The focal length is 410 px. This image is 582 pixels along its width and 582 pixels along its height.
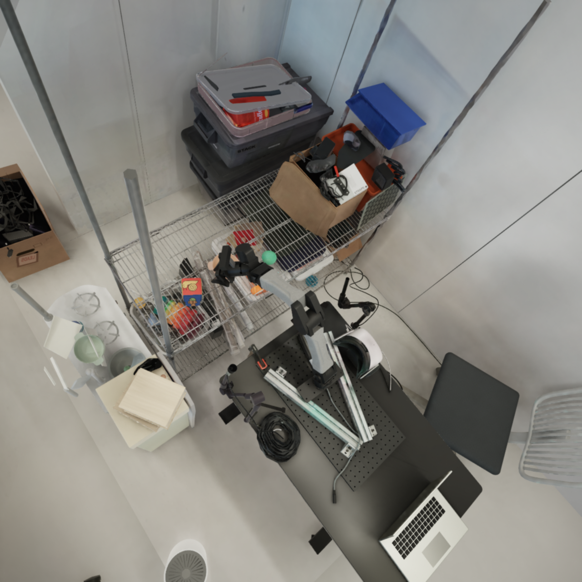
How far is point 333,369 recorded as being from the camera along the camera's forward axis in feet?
4.957

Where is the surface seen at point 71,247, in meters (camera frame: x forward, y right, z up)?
(2.481, -1.339, 0.264)

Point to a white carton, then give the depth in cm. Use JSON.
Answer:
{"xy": [357, 183], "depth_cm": 185.0}

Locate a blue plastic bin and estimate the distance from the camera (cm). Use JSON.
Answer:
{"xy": [398, 127], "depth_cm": 170.2}

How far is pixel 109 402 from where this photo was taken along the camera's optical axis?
142.1 cm

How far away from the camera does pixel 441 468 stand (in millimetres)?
1655

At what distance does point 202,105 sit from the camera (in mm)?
1997

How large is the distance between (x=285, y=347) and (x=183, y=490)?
1034mm

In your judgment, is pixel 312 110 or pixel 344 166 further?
pixel 312 110

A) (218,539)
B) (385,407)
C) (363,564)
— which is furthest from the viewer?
(218,539)

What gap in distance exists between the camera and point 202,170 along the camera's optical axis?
226.6cm

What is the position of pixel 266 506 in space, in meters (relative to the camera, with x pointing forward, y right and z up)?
(2.152, -0.128, -1.137)

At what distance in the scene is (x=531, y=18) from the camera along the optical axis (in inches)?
48.28

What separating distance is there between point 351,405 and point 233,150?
1312mm

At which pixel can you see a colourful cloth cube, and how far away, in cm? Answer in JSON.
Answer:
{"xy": [191, 293], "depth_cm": 167.8}

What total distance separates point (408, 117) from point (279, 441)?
4.735 feet

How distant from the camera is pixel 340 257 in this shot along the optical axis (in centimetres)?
248.6

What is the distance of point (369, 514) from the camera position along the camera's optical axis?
1529 mm

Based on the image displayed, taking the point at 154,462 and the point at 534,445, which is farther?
the point at 154,462

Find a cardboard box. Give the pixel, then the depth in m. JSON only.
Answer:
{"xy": [308, 213], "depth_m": 1.946}

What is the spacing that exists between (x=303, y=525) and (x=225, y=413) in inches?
28.22

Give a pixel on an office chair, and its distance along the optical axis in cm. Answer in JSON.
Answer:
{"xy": [482, 425], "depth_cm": 207.0}

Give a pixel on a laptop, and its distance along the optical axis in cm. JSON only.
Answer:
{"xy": [404, 539], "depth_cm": 150.4}
